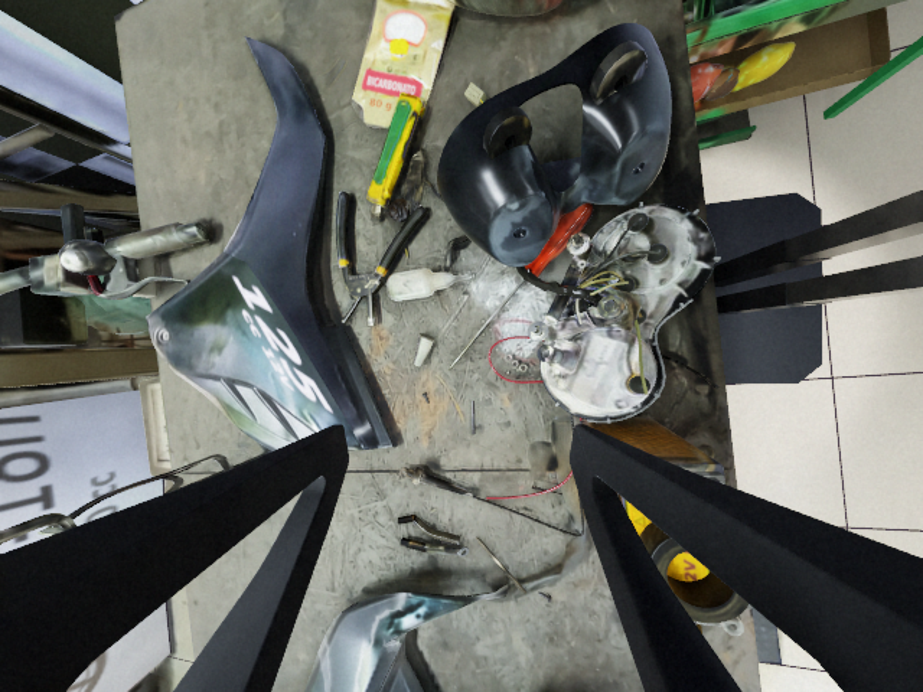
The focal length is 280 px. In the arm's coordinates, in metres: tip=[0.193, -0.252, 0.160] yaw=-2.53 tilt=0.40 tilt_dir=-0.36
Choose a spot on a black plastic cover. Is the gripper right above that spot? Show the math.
Black plastic cover: pixel (629, 67)
Going straight down, the gripper lands at: (510, 363)
Offset right in the image ≈ 0.086 m
Offset up in the image ≈ 0.218 m
Image right, in the arm's axes = (cos(yaw), sin(yaw)) = (cos(-2.53), sin(-2.53)) = (-0.819, -0.574)
Image up, in the arm's axes = (-sin(yaw), cos(yaw)) = (0.574, -0.819)
Move = offset right × image right + offset up × image up = 0.086 × (-0.819, -0.574) + 0.218 × (0.574, -0.819) = (0.055, -0.228) m
Goal = tip + move = (0.193, -0.252) + (0.055, -0.228) = (0.248, -0.480) m
Distance to move = √(0.055² + (-0.228)²) = 0.235 m
Lined up (within 0.02 m)? 0.235 ≥ 0.02, so no
